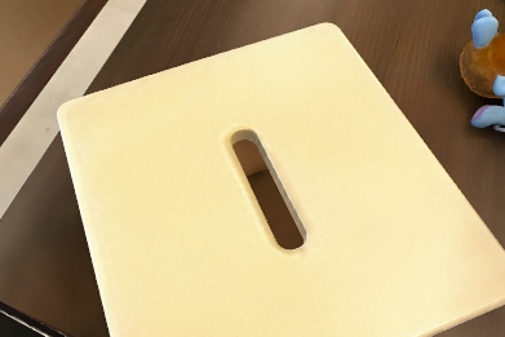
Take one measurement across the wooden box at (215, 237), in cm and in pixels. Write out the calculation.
Real span ≈ 14.8 cm
Opposite edges: (98, 288), (427, 147)
Apparent span = √((427 - 98)² + (288 - 147)²) = 358 px
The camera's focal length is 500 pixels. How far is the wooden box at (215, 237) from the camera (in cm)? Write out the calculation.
Distance = focal length × real span / apparent span = 500 × 14.8 / 358 = 20.7 cm
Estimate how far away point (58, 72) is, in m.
1.34
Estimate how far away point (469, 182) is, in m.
0.33
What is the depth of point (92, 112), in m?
0.23
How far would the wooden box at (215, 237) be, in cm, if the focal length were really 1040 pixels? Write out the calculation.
Distance = focal length × real span / apparent span = 1040 × 14.8 / 358 = 43.0 cm
